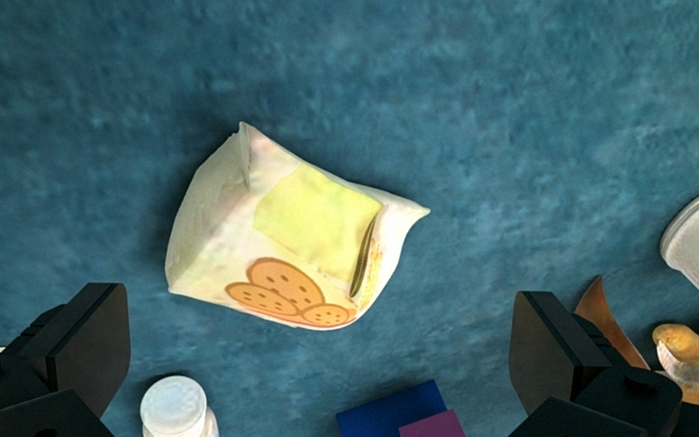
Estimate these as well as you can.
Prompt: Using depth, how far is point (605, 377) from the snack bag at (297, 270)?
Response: Approx. 16.5 centimeters.

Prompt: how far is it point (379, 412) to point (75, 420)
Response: Approx. 36.1 centimeters.

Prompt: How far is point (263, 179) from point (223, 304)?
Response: Approx. 7.9 centimeters.

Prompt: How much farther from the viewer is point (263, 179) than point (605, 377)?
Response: Approx. 12.2 centimeters.

